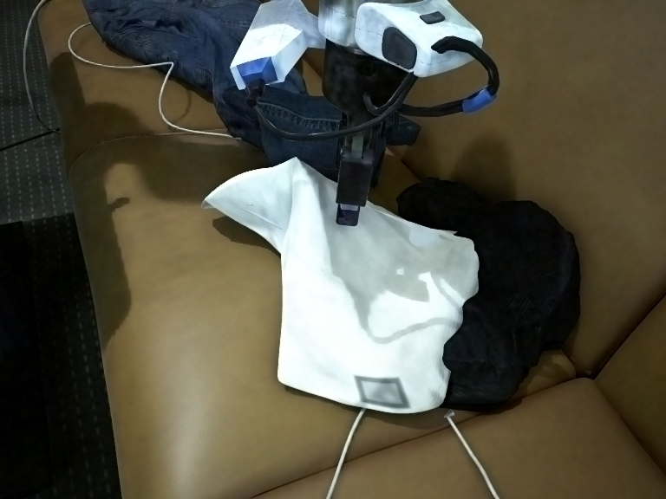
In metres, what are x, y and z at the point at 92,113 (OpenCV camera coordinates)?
(-0.398, -0.226, 0.861)

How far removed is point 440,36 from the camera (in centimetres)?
36.4

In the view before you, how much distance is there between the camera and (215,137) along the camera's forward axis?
2.763 ft

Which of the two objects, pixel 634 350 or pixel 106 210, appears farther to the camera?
pixel 106 210

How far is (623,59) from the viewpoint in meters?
0.544

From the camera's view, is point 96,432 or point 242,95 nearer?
point 242,95

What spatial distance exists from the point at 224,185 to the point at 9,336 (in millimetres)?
608

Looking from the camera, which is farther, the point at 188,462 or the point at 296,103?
the point at 296,103

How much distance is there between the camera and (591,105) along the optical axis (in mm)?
569

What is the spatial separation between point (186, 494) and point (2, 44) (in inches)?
80.18

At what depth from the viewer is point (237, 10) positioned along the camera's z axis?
100.2 centimetres

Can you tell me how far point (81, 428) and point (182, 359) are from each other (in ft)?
1.768

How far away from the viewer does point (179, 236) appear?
2.090 feet

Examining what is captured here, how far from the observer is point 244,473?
0.461m

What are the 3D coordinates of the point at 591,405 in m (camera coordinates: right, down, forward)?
(0.296, 0.179, 0.596)

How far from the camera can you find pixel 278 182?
551mm

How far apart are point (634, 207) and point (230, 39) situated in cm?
70.1

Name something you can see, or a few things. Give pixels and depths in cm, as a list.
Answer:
- white cloth [349, 311]: 51.5 cm
- black cloth [522, 263]: 58.4 cm
